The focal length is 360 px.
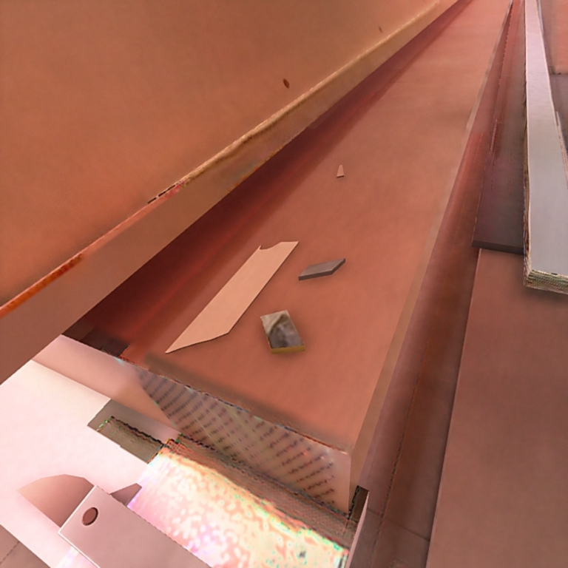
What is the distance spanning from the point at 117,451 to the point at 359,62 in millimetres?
428

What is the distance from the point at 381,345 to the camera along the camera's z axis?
15.9cm

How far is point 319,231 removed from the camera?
0.23 m

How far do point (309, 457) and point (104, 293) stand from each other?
0.371ft

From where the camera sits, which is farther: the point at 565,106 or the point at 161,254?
the point at 565,106

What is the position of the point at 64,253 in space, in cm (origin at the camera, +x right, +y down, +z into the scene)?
(-10.5, -1.5, 17.1)

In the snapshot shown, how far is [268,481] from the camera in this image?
0.590 ft

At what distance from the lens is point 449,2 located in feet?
2.54

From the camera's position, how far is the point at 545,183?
0.35m

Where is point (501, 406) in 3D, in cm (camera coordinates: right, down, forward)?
(13.4, 7.6, 22.2)

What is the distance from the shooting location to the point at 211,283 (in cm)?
20.2

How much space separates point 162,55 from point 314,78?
18.2 cm

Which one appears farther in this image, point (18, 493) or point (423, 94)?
point (423, 94)

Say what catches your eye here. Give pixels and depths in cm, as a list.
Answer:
- small mottled chip [289, 338]: 16.1 cm
- grey sheet [489, 234]: 33.4 cm
- long thin strip [537, 134]: 43.9 cm
- folding knife [103, 525]: 16.5 cm

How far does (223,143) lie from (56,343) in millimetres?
168

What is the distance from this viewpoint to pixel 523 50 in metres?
0.79

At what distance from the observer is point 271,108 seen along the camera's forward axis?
0.995 feet

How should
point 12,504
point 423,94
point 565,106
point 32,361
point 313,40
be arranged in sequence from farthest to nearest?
point 565,106 → point 423,94 → point 313,40 → point 32,361 → point 12,504
